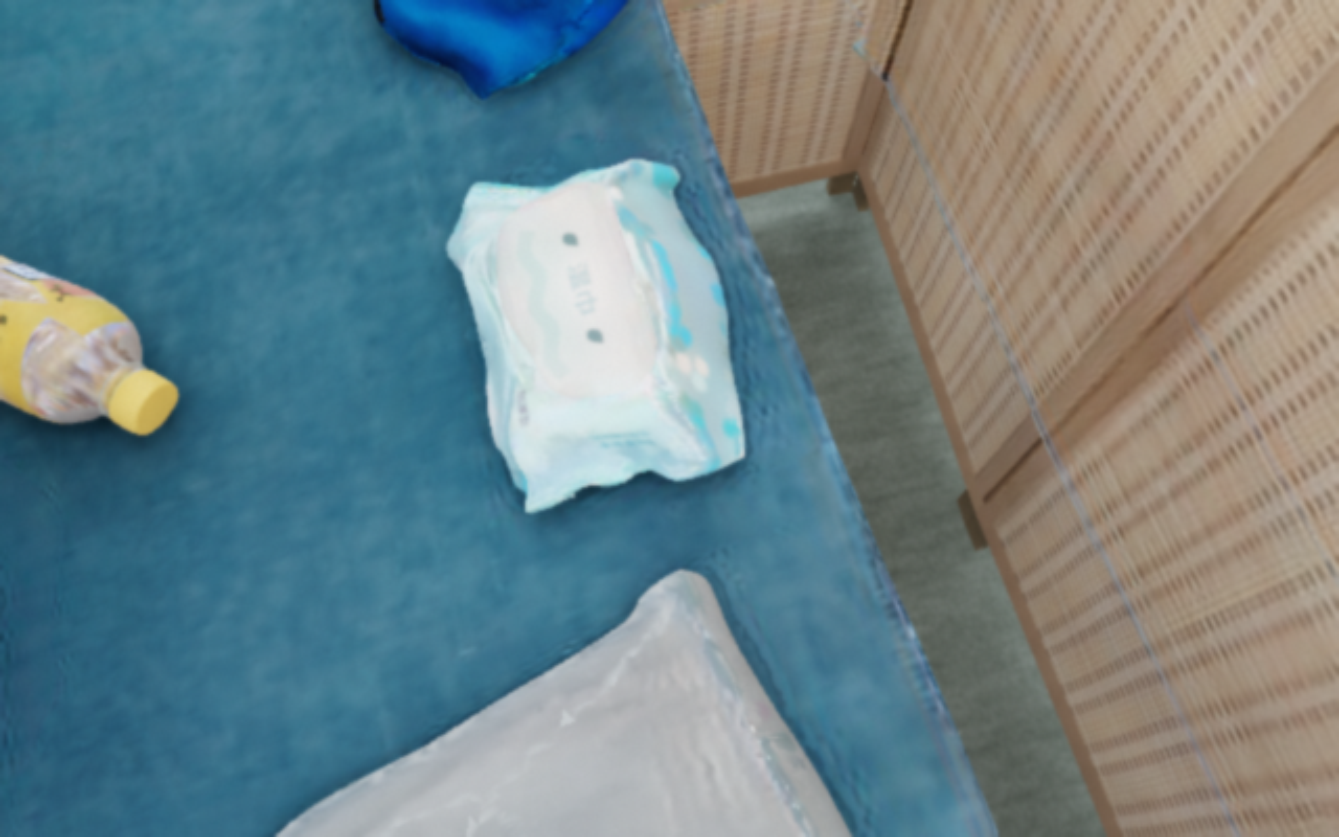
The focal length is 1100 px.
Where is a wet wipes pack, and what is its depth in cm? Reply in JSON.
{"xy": [595, 360], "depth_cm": 55.2}
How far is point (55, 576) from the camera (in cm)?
56.3
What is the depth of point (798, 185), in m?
1.515
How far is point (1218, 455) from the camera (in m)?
0.828
